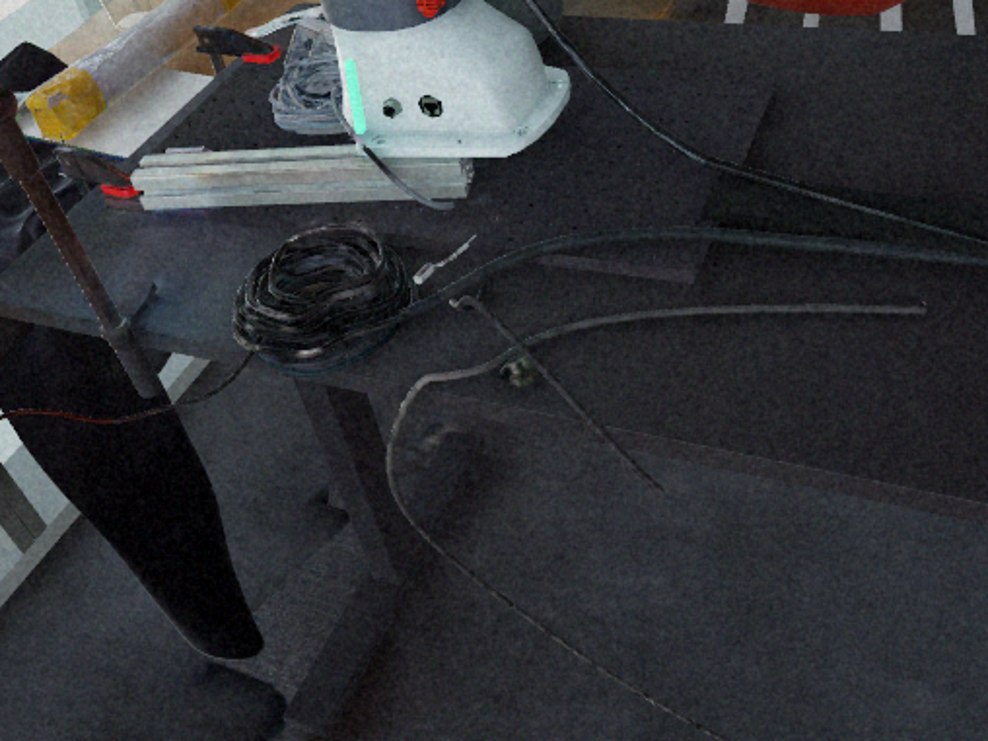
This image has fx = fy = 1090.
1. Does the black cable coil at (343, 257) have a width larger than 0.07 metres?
Yes
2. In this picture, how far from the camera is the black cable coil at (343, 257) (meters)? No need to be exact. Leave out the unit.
0.97
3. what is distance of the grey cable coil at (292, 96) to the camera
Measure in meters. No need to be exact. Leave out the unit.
1.15
